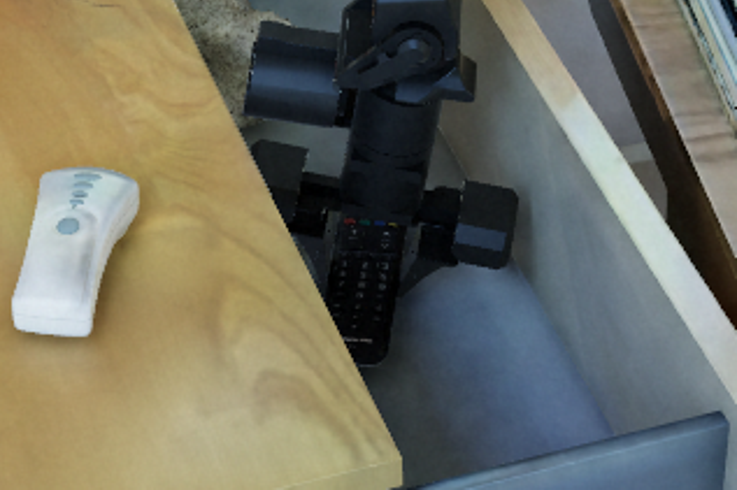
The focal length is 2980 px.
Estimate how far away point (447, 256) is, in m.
2.03
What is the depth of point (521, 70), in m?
2.01
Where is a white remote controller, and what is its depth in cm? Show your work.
Location: (56, 289)
Opposite edges: (28, 240), (106, 259)
Size in the image = sqrt((106 - 28)**2 + (259 - 240)**2) = 80 px
Physical size ~ 4.8 cm
Depth = focal length * physical size / size in the image = 2980 * 4.8 / 80 = 178.8 cm
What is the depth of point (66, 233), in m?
1.77
